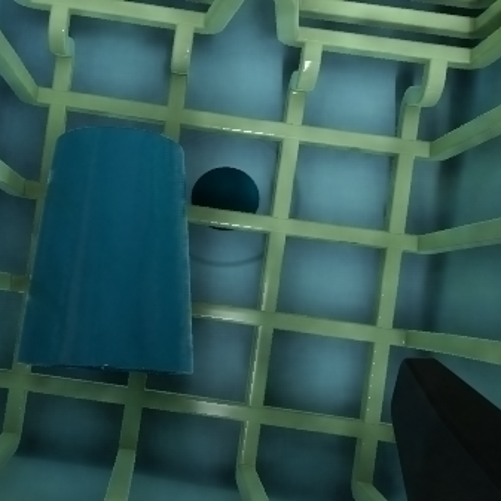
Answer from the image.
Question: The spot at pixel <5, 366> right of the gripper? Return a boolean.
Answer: false

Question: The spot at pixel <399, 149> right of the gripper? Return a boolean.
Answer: true

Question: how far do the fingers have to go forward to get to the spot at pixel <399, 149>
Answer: 10.5 centimeters

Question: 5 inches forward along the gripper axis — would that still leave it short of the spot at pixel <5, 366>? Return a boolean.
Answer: false

